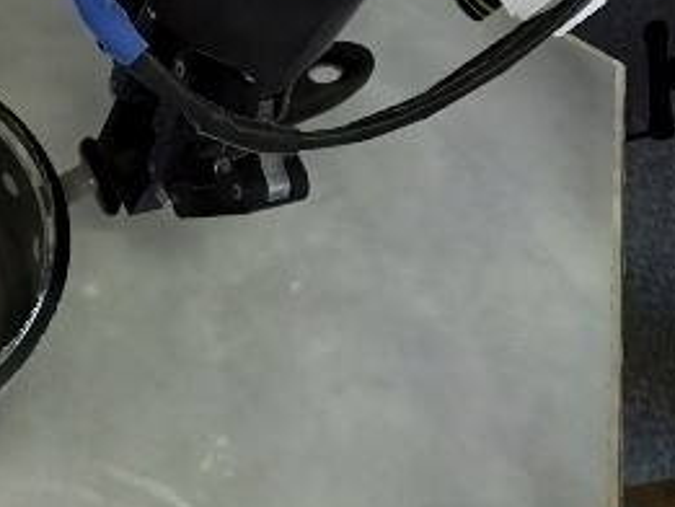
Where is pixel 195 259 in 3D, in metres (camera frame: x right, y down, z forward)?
(-0.082, 0.004, 0.444)

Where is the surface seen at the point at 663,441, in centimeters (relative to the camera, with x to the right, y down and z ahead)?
(63.3, 36.8, 160.8)

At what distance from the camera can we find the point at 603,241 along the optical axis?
0.607 meters

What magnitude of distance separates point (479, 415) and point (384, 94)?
23.2 cm

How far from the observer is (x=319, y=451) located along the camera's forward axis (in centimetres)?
43.0

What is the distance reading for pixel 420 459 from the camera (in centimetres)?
45.7

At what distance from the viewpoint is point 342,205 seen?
50.8 centimetres

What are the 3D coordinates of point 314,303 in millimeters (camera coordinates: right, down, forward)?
(-15, 30, 468)

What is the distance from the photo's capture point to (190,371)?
41.5cm

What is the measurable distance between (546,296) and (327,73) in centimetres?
21.6

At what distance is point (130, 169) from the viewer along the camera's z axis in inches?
13.27

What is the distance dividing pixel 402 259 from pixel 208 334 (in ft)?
0.476

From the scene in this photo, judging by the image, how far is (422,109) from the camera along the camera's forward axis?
0.244 m

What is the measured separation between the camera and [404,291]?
502mm

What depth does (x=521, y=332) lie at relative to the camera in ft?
1.745
